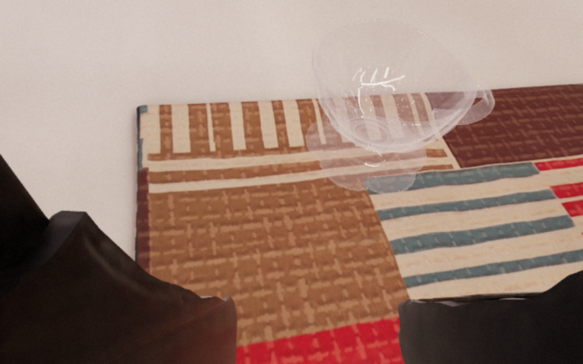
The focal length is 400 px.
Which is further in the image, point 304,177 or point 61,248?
point 304,177

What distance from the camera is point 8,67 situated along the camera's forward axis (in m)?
0.334

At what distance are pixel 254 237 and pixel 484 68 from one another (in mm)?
311

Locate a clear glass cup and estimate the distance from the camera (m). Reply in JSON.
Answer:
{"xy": [390, 90], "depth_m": 0.311}

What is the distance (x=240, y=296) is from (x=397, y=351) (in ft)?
0.317

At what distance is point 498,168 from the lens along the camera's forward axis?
0.324 m

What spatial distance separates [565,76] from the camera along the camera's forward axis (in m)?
0.418

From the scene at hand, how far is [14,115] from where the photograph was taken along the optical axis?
0.304m

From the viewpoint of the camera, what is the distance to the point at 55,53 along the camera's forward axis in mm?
351

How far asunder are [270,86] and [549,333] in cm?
33.1

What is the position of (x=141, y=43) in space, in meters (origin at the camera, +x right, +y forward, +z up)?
(-0.141, 0.372, 0.130)

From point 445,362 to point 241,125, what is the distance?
260 millimetres

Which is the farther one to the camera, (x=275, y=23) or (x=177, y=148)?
(x=275, y=23)

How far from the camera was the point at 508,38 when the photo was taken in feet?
1.479

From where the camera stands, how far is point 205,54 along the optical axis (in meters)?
0.373

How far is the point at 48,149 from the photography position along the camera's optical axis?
0.946ft

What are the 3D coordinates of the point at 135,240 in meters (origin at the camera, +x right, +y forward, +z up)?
(-0.098, 0.249, -0.037)

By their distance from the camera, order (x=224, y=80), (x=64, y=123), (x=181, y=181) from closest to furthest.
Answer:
(x=181, y=181) < (x=64, y=123) < (x=224, y=80)
